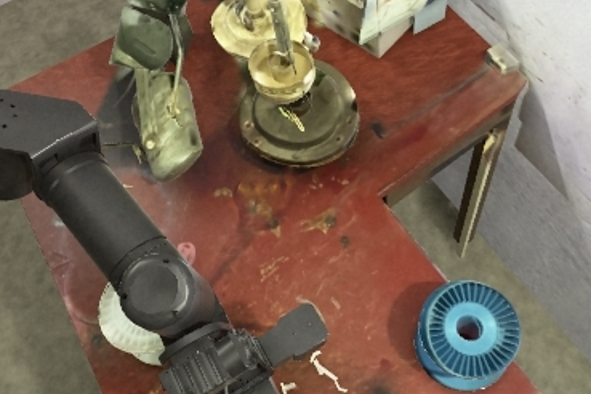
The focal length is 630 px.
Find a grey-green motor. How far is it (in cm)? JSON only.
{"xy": [175, 124], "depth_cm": 101.4}
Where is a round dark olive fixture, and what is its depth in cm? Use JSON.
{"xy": [309, 111], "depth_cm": 105.1}
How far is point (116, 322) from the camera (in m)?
0.881
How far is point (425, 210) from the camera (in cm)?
183.1
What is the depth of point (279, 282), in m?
0.987
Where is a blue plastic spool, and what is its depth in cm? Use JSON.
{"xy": [478, 359], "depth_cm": 81.9}
